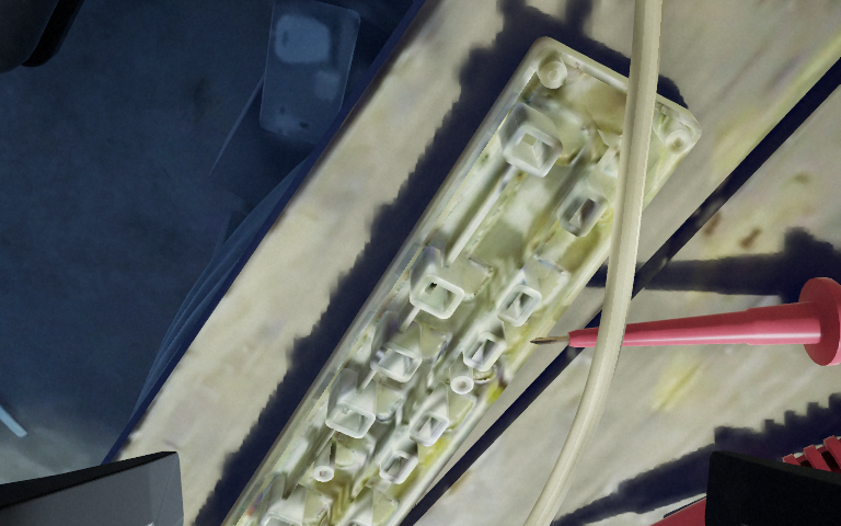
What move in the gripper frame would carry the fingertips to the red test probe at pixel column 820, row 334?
Right: 12.8cm; down: 2.2cm; forward: 13.9cm.
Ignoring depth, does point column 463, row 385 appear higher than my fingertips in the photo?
Yes.
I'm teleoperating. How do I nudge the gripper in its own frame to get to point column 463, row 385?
Right: 1.1cm; down: 4.4cm; forward: 15.0cm.
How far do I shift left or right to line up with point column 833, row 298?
Right: 12.9cm.
